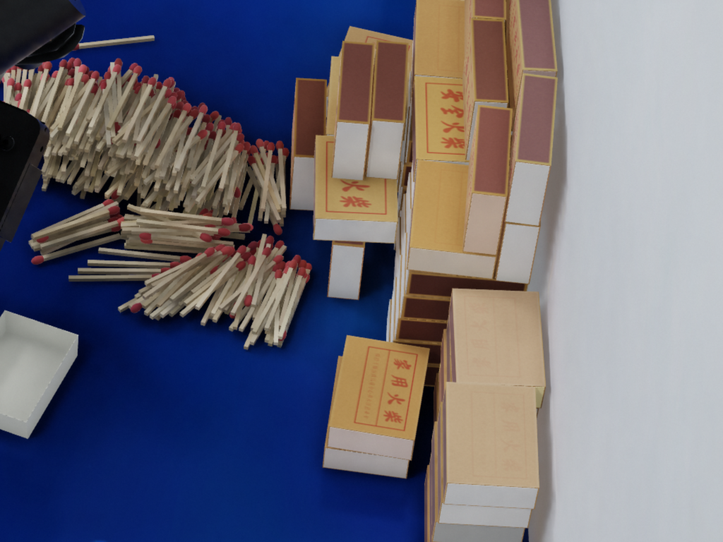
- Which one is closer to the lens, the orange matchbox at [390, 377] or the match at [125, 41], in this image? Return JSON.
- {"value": "orange matchbox"}
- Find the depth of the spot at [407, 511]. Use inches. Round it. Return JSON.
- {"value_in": 41}
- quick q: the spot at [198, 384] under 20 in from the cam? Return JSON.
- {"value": false}
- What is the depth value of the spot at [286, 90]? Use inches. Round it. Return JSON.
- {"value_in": 47}
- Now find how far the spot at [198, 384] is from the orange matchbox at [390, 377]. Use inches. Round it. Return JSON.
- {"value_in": 3}
